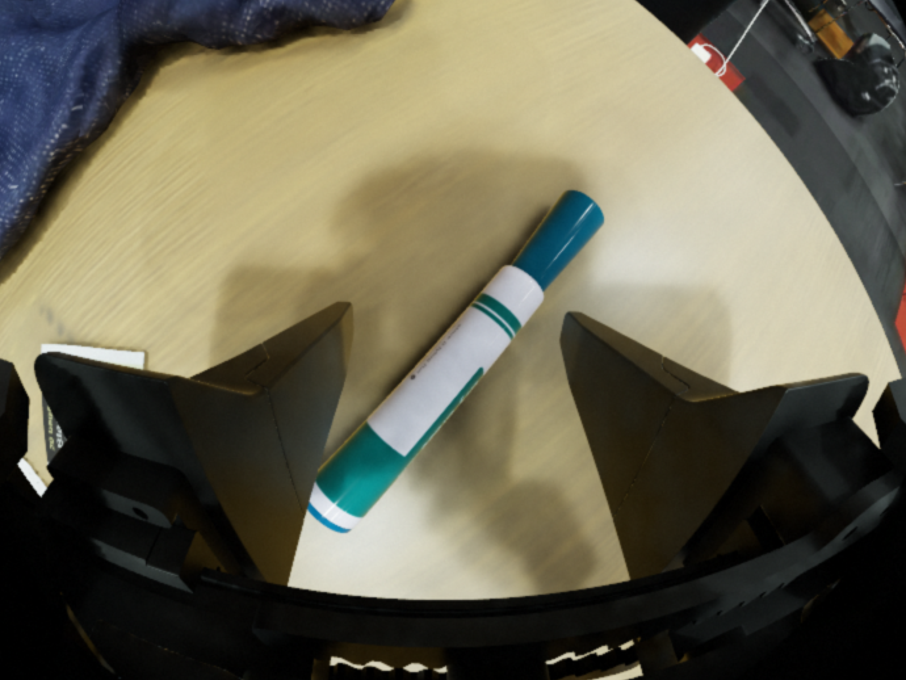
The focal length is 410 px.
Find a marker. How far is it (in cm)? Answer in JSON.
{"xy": [493, 314], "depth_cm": 11.8}
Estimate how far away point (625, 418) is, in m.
0.08
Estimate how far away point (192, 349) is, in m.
0.12
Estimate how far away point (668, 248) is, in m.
0.15
